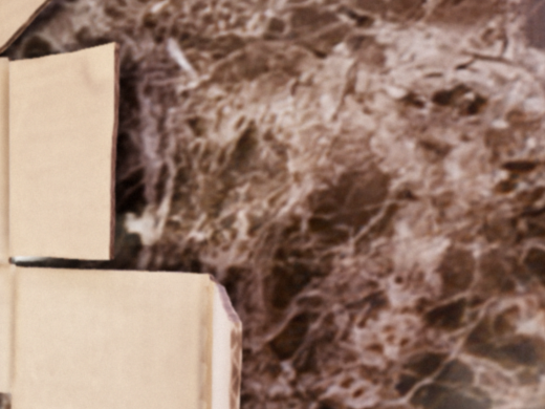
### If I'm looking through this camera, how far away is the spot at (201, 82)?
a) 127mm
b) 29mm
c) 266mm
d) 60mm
a

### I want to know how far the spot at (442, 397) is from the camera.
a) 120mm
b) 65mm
a

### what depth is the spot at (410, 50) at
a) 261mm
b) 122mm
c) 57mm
b

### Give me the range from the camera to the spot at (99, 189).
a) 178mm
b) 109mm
b

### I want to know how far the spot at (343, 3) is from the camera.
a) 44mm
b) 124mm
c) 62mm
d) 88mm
b

